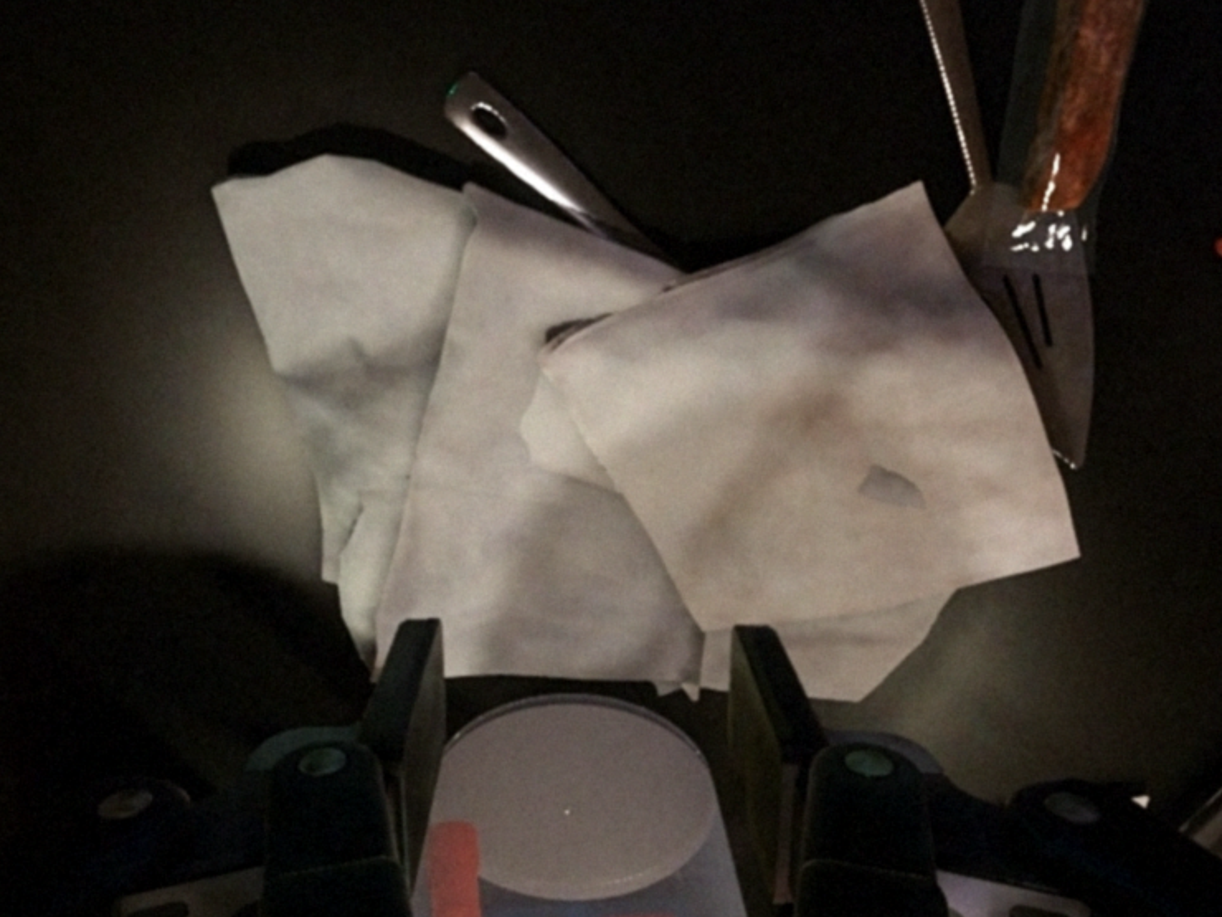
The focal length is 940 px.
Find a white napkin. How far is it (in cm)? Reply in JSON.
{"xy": [854, 370], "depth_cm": 35.5}
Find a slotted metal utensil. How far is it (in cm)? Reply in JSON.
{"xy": [1069, 359], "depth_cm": 37.6}
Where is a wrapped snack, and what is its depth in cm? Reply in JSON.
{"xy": [1067, 85], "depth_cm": 32.6}
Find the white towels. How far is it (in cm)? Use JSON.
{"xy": [448, 281], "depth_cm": 36.2}
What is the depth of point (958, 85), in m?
0.34
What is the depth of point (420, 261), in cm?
35.3
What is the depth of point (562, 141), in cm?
35.1
